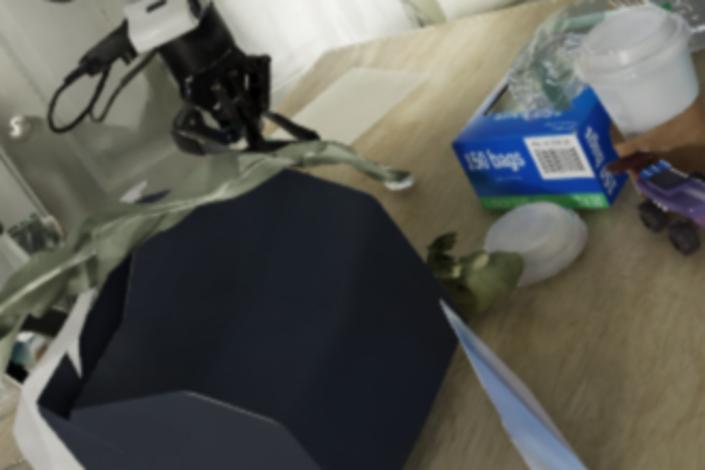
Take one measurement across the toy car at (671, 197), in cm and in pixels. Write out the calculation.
Real span ≈ 5.8 cm
Edges: (648, 230), (692, 171)
Apparent span = √((692 - 648)² + (230 - 171)²) = 74 px
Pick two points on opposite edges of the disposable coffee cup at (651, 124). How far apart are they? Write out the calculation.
Real span ≈ 7.6 cm
Edges: (611, 139), (704, 105)
Apparent span = √((704 - 611)² + (139 - 105)²) = 99 px
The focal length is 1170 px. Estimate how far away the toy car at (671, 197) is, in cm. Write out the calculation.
Depth = focal length × real span / apparent span = 1170 × 5.8 / 74 = 91.7 cm
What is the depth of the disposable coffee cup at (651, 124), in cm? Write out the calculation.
Depth = focal length × real span / apparent span = 1170 × 7.6 / 99 = 89.8 cm
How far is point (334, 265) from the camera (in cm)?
81.3
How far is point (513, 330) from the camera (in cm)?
89.5
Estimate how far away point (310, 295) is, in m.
0.800
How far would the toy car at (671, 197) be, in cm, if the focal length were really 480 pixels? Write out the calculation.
Depth = focal length × real span / apparent span = 480 × 5.8 / 74 = 37.6 cm
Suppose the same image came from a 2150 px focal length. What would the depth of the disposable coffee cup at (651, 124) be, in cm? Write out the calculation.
Depth = focal length × real span / apparent span = 2150 × 7.6 / 99 = 165.1 cm
